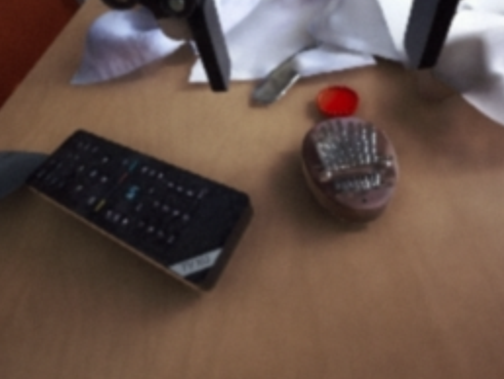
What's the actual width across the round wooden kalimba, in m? 0.050 meters
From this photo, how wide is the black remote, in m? 0.055 meters
